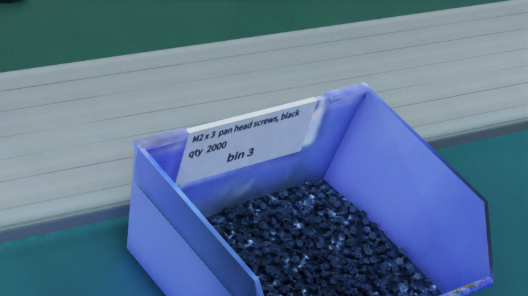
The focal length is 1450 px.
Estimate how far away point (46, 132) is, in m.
0.566
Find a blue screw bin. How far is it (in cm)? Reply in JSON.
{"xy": [376, 155], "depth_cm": 56.6}
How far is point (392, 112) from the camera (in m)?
0.559
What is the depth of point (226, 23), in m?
0.716
